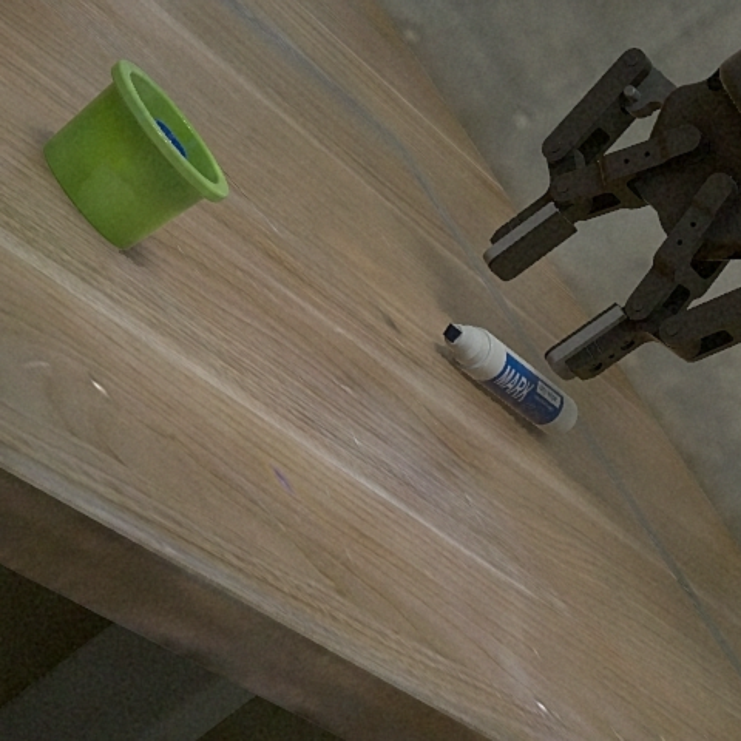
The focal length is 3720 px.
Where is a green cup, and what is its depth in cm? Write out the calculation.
Location: (119, 156)
Edges: (87, 105), (173, 219)
Size in pixels = sqrt((173 - 87)^2 + (219 - 105)^2) = 143 px
Physical size: about 4.2 cm
Distance = focal length * physical size / size in pixels = 3720 * 4.2 / 143 = 109.3 cm
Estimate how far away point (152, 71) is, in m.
1.346
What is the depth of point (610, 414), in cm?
179.3
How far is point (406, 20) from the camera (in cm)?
205.9
